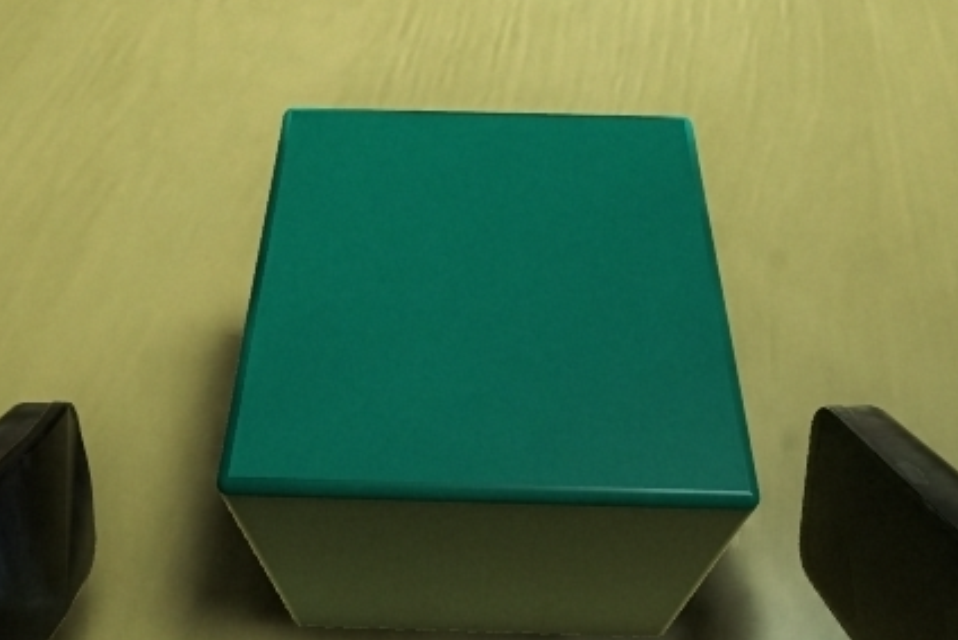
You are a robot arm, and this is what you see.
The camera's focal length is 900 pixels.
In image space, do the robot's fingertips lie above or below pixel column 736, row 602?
Above.

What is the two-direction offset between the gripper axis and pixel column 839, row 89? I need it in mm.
79 mm right and 40 mm up.

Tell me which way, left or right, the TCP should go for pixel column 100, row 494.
Left.

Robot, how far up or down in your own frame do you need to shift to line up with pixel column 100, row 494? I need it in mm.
15 mm down.

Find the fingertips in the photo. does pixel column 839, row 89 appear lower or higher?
Higher.

